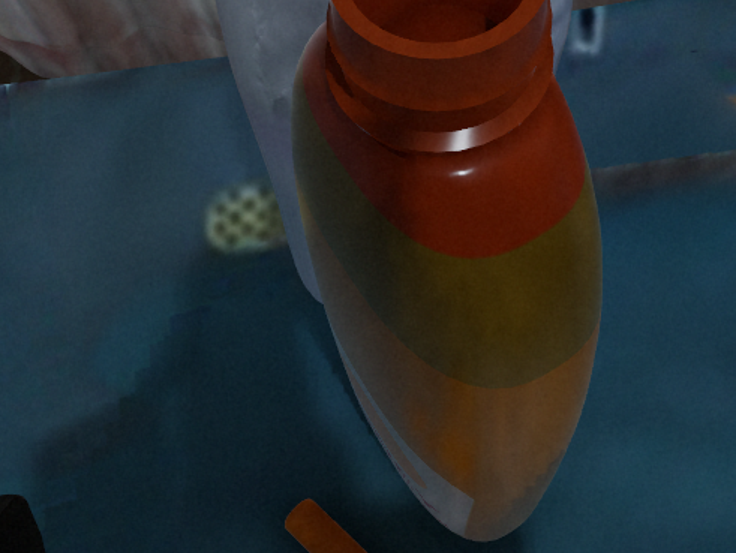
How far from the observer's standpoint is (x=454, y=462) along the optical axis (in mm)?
172

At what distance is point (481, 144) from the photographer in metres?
0.100

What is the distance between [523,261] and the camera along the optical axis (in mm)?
110

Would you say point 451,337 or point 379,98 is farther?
point 451,337

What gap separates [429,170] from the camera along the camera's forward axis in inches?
4.07

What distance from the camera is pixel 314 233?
0.500 ft

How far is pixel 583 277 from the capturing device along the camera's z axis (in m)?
0.119

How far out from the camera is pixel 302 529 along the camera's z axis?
0.882 feet

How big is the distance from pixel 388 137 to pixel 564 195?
24mm

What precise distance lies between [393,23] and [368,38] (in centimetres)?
2.4

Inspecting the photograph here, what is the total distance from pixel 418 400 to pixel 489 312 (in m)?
0.042

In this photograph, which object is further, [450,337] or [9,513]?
[450,337]

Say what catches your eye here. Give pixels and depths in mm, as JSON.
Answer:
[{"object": "orange bottle", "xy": [474, 303], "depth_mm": 114}]

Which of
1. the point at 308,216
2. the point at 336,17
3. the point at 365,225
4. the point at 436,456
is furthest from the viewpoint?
the point at 436,456

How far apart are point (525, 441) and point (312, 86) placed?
7.6 centimetres

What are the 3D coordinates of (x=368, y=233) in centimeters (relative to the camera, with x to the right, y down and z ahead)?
(0.0, -0.6, 11.9)

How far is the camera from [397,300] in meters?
0.125

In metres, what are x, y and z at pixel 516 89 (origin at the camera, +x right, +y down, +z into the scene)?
(0.017, -0.021, 0.098)
